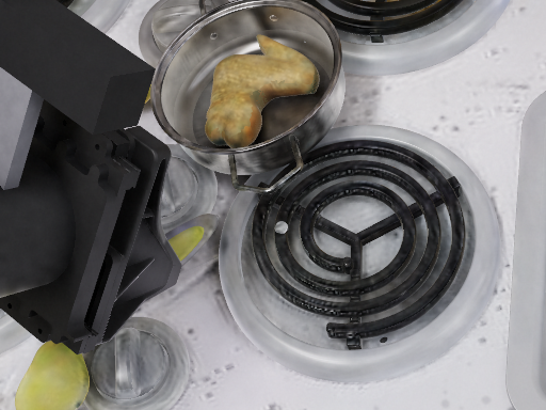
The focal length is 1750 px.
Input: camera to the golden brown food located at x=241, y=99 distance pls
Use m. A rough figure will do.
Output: about 0.85 meters
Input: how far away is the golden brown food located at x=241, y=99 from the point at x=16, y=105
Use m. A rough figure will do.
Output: about 0.19 meters
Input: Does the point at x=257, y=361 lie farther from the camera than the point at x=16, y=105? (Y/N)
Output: Y
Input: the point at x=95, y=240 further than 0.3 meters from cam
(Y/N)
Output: Y
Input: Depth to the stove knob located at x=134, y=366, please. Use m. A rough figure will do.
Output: about 0.81 meters
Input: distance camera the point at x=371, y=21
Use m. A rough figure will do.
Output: about 0.88 meters
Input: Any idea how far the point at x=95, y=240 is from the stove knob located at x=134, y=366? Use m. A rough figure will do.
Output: about 0.11 meters
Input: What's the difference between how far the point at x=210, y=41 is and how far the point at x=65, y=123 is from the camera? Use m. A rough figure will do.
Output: about 0.17 meters
